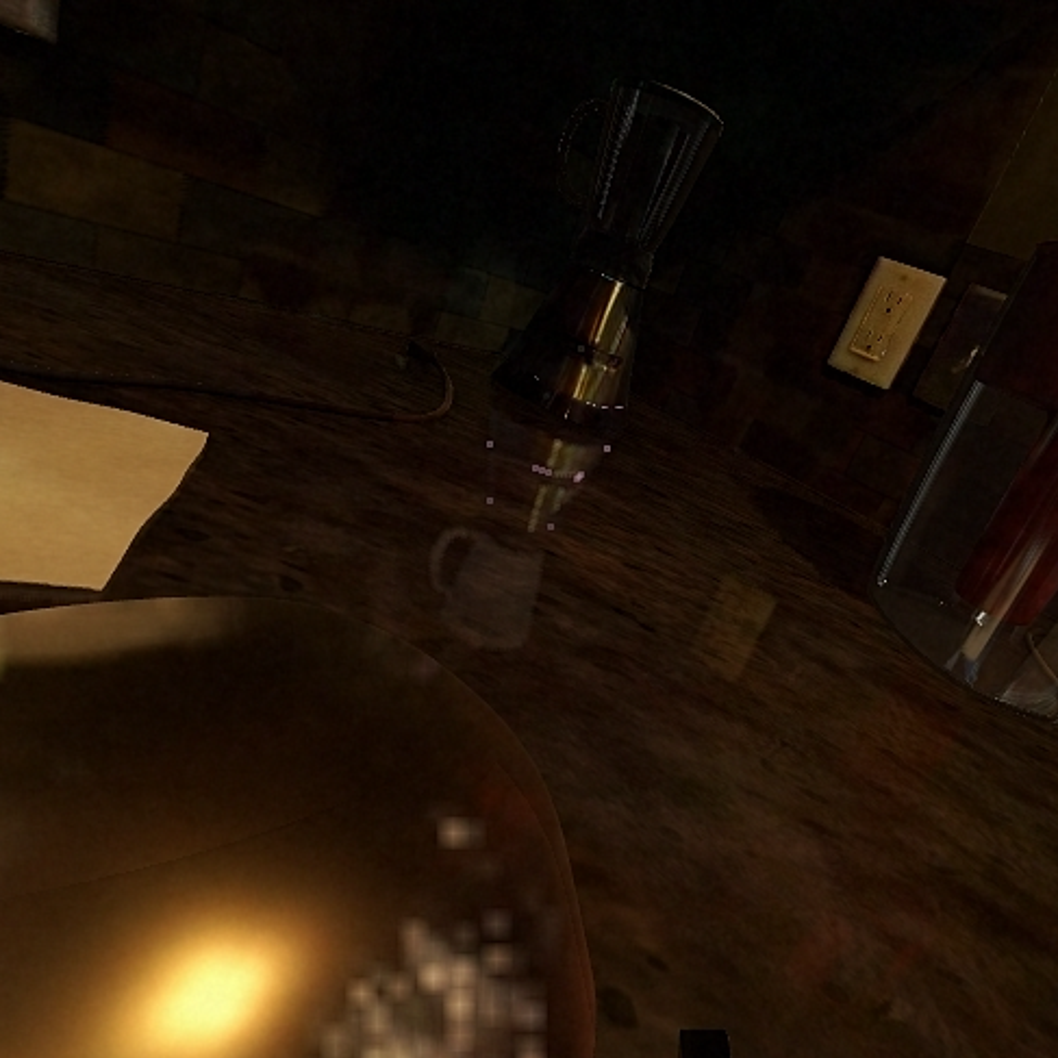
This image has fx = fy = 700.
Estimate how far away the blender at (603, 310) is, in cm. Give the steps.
Real size ≈ 17.0 cm
Endpoints: (551, 414), (635, 247)
Apparent size = √((635 - 551)² + (414 - 247)²) = 187 px
Depth = focal length × real size / apparent size = 700 × 17.0 / 187 = 63.6 cm
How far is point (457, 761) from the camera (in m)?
0.084
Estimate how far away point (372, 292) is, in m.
0.671
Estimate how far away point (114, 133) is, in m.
0.475
